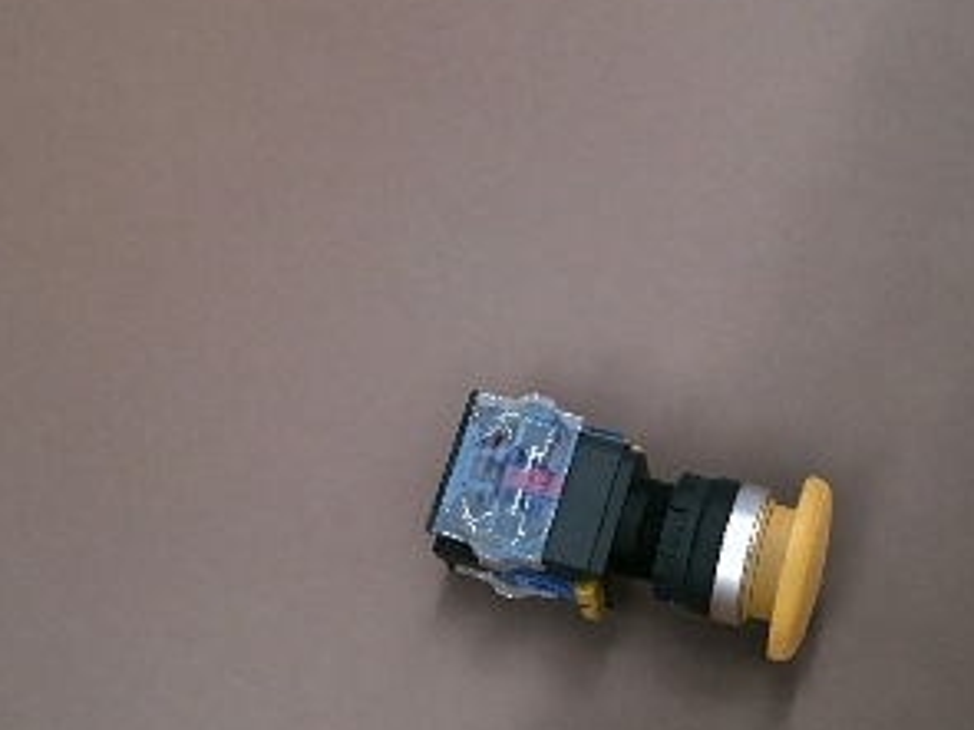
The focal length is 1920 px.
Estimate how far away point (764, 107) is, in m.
0.47
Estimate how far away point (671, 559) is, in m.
0.39
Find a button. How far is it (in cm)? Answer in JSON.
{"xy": [543, 503], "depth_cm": 39.9}
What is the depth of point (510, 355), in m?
0.45
